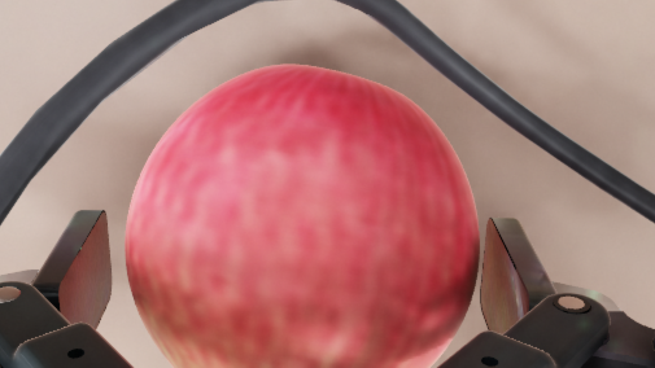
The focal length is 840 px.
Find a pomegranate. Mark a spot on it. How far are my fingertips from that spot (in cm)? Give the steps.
Where the fingertips would meet: at (292, 226), depth ≈ 20.2 cm
Pomegranate: at (365, 214), depth ≈ 15.2 cm
Ahead = object depth - fingertip depth = 15.2 - 20.2 = -5.0 cm
Right of the fingertips ≈ 1.4 cm
Down from the fingertips ≈ -0.8 cm
Straight-line distance = √(ahead² + right² + down²) = √((-5.0)² + 1.4² + (-0.8)²) = 5.3 cm
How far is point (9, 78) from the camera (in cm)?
21.3
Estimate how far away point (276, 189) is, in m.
0.15
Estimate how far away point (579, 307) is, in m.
0.14
